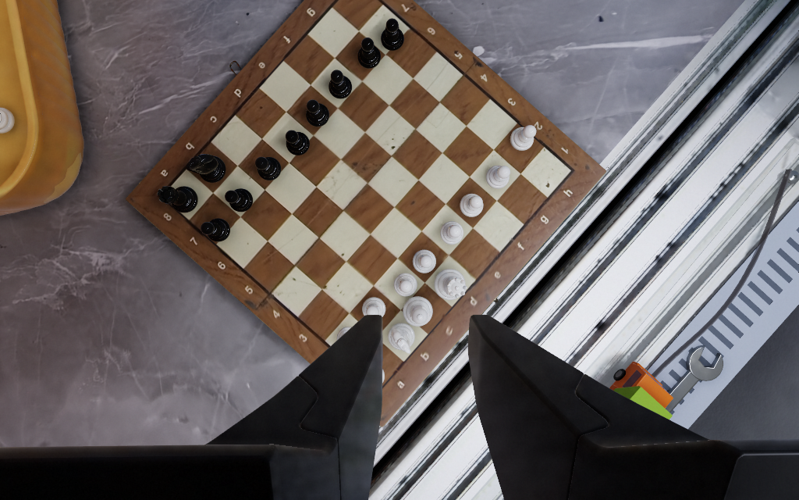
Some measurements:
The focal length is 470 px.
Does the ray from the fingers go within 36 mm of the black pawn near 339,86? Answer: No
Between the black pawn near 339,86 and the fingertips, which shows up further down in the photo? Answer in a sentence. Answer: In the photo, the fingertips appear further down.
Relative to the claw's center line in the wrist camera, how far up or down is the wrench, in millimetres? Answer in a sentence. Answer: In the wrist view, the vertical jog that puts the tool tip in line with the wrench is 140 mm down.
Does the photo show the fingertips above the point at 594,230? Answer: No.
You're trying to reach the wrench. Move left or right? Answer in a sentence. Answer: To line up with the wrench, the gripper must shift right.
